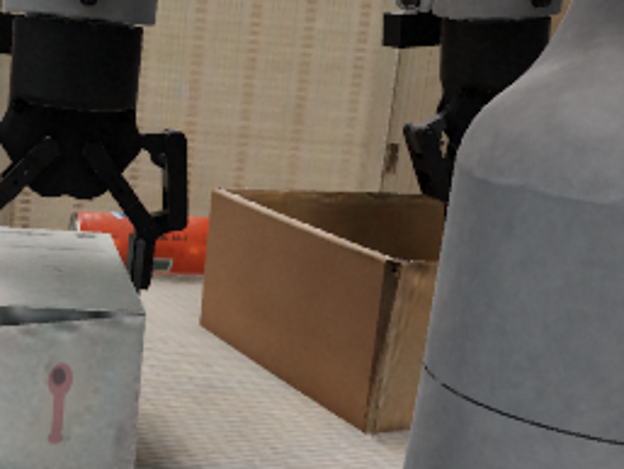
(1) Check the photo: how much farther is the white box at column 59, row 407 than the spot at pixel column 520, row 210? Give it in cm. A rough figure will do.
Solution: The white box at column 59, row 407 sits 25 cm further back.
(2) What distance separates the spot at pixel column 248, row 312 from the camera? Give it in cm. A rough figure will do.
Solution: Maybe 86 cm.
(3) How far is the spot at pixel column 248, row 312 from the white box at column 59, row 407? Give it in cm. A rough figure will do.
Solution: Roughly 30 cm.
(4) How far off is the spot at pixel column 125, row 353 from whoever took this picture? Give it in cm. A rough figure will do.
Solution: Close to 58 cm.
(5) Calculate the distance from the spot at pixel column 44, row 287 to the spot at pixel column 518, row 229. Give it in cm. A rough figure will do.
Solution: 34 cm
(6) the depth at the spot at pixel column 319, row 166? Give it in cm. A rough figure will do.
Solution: I'd say 146 cm.
